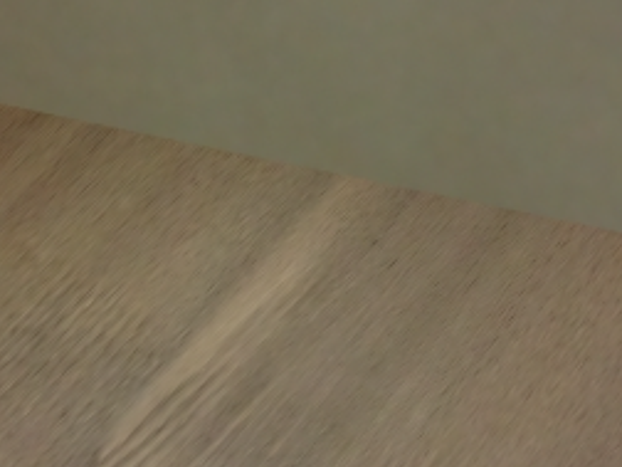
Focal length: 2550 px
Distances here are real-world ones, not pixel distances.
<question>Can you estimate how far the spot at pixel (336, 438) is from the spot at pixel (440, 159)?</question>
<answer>21cm</answer>
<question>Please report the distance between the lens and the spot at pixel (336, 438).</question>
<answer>139cm</answer>
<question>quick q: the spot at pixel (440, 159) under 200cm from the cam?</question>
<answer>yes</answer>
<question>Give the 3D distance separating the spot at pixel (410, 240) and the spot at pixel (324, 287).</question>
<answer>6cm</answer>
